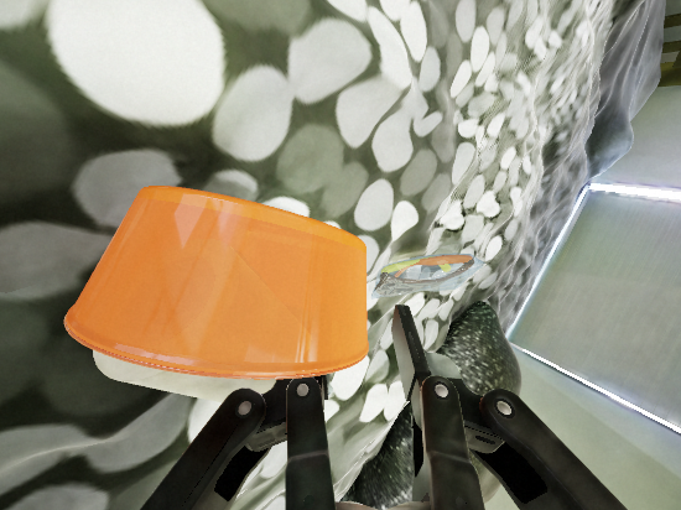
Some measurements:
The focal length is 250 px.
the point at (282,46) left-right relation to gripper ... left
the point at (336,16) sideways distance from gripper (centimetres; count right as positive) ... -1.3
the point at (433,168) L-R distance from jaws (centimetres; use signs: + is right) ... +7.7
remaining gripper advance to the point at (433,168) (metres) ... 0.152
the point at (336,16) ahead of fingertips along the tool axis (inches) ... 2.3
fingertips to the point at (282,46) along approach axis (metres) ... 0.045
